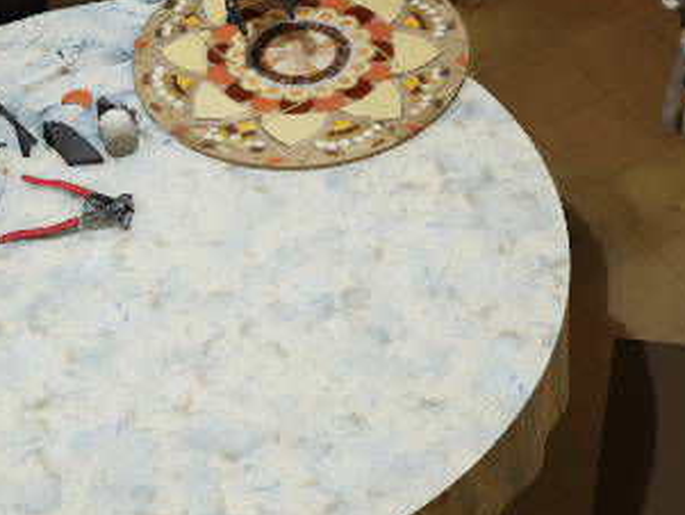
How far away does the red handled tile nippers at column 117, row 213 sit from the point where this was shot?
about 281 centimetres
How much distance separates the camera from the surface at column 447, row 60?
about 304 centimetres
Where along the depth axis is the surface at column 633, row 504, counting from the camera?
about 284 centimetres
Using depth, how far is the red handled tile nippers at column 117, row 213 from the surface at column 633, row 504?
about 85 centimetres
How far is the surface at column 215, row 19 from where the picture was taken?
about 313 centimetres
